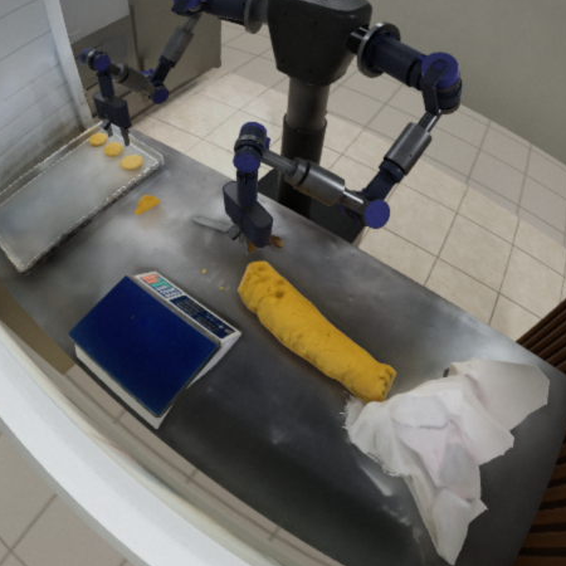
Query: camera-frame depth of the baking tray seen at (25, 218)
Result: Approximately 1.197 m.
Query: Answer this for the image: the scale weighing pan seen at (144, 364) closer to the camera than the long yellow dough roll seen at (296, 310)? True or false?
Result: True.
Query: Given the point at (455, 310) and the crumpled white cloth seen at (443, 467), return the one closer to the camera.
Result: The crumpled white cloth seen at (443, 467), I think.
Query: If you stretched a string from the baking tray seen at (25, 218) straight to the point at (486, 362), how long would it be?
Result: My estimate is 1.522 m.
